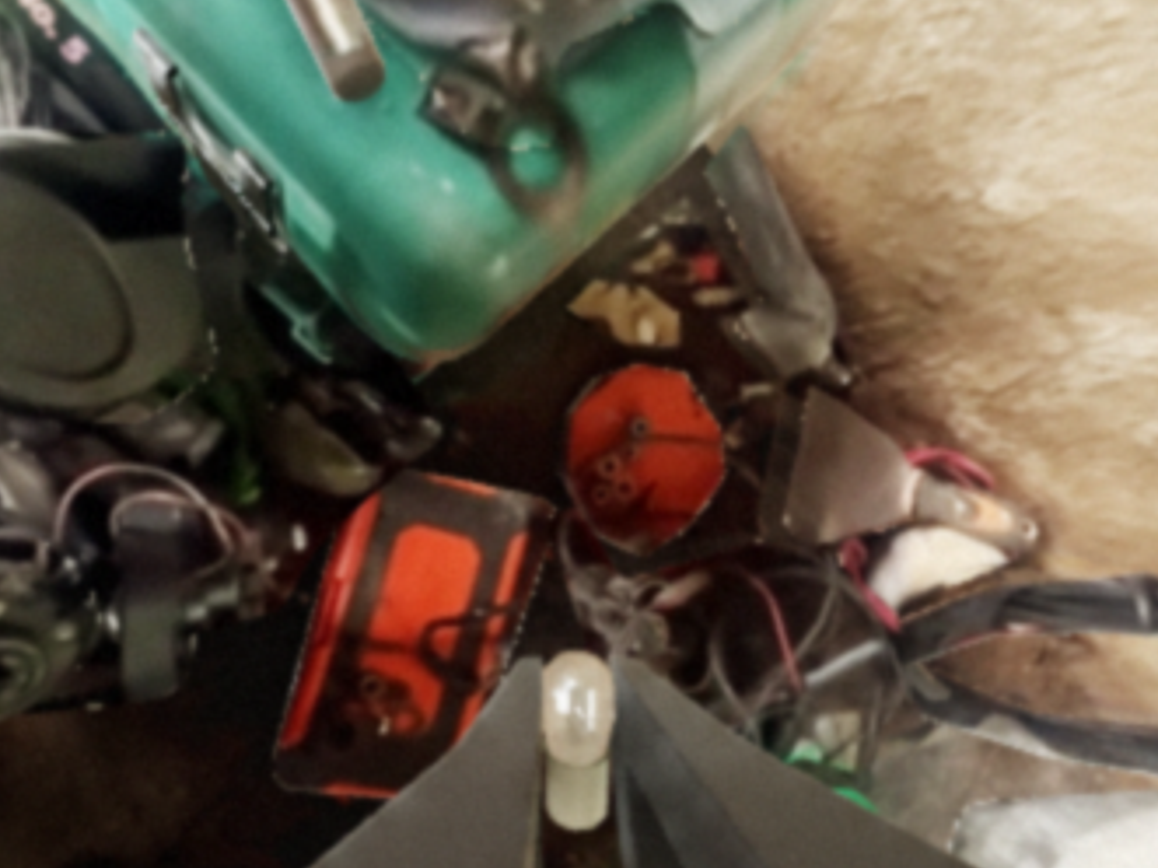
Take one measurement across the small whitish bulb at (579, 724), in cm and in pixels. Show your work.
Real size ≈ 2.6 cm
Opposite edges: (579, 651), (579, 828)
Size in the image = 828 − 651 = 177 px
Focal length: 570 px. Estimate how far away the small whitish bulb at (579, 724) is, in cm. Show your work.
Depth = focal length × real size ÷ size in the image = 570 × 2.6 ÷ 177 = 8.4 cm
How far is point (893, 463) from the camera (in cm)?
33.9
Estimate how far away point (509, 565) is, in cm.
27.2
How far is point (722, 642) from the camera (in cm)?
30.2
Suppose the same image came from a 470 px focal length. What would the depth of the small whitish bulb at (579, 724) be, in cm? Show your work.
Depth = focal length × real size ÷ size in the image = 470 × 2.6 ÷ 177 = 6.9 cm
